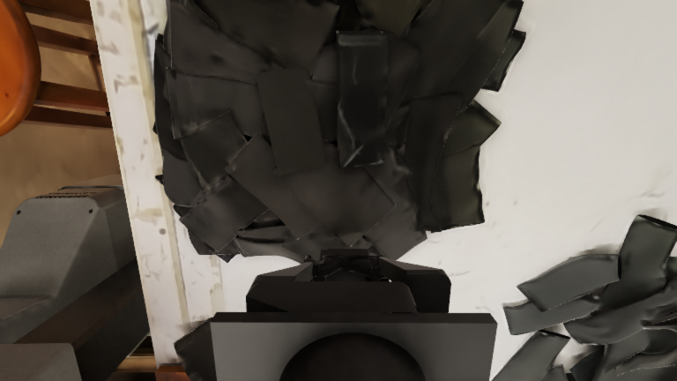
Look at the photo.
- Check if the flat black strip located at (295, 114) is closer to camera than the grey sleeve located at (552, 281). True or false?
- true
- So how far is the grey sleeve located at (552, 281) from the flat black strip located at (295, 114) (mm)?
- approx. 358 mm
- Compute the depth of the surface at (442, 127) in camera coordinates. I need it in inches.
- approx. 12.0 in
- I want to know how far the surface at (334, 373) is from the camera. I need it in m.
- approx. 0.093 m
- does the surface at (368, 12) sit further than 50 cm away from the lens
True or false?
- false
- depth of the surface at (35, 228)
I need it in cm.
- approx. 74.6 cm
